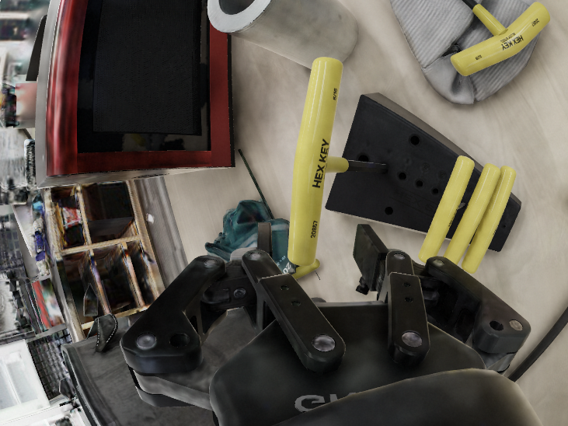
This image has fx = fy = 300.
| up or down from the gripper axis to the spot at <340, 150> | up |
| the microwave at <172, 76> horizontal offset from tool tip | left 0.148 metres |
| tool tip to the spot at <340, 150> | 0.213 metres |
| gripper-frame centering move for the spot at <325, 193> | right 0.050 metres / down 0.035 metres |
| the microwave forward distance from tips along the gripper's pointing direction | 0.234 metres |
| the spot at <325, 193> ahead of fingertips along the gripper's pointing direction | 0.203 metres |
